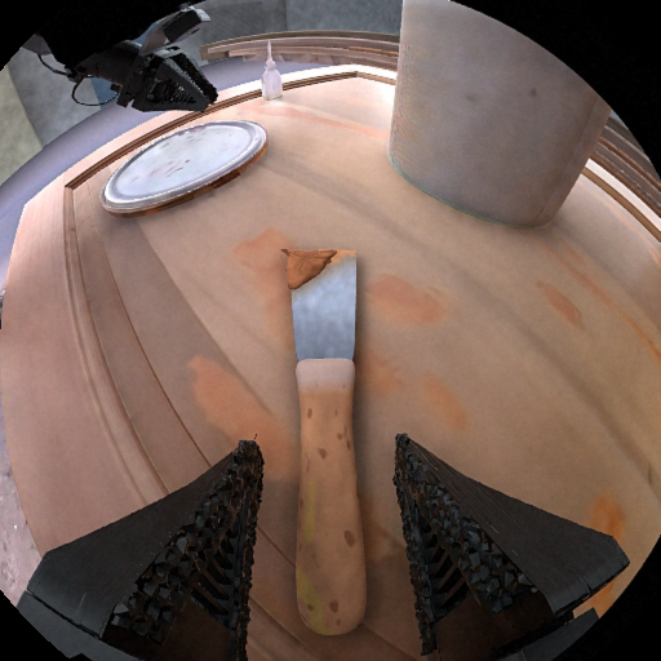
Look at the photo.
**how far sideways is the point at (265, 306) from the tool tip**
From here, 30 mm to the left.

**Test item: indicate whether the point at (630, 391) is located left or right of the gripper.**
Right, as far as I can tell.

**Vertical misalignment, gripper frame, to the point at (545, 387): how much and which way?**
You need 3 mm up.

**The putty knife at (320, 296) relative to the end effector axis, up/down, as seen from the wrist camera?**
Should be 39 mm up.

